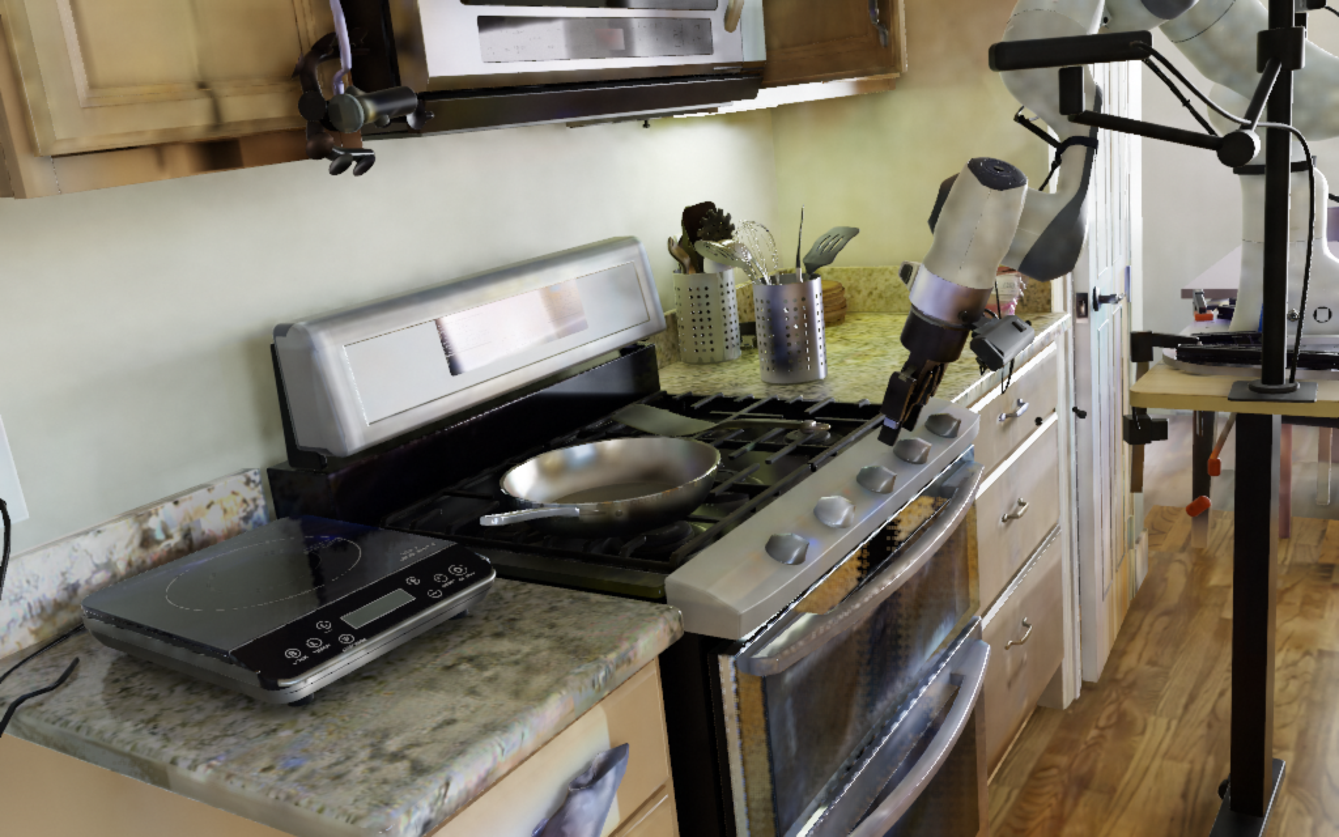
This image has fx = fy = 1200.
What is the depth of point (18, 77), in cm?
98.0
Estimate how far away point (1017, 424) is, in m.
2.25
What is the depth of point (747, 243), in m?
2.65
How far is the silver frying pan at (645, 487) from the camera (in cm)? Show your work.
Physical span: about 24.0 cm
Edges: (507, 498), (715, 477)
Apparent span = sqrt((715 - 507)^2 + (498 - 477)^2) = 209 px
Depth = focal length * physical span / apparent span = 1200 * 24.0 / 209 = 137.8 cm
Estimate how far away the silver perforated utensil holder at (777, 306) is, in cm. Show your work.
Physical span: about 11.8 cm
Edges: (757, 332), (824, 326)
Apparent span = sqrt((824 - 757)^2 + (332 - 326)^2) = 67 px
Depth = focal length * physical span / apparent span = 1200 * 11.8 / 67 = 211.3 cm
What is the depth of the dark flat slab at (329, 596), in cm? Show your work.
Physical span: about 31.4 cm
Edges: (159, 664), (460, 545)
Apparent span = sqrt((460 - 159)^2 + (664 - 545)^2) = 324 px
Depth = focal length * physical span / apparent span = 1200 * 31.4 / 324 = 116.3 cm
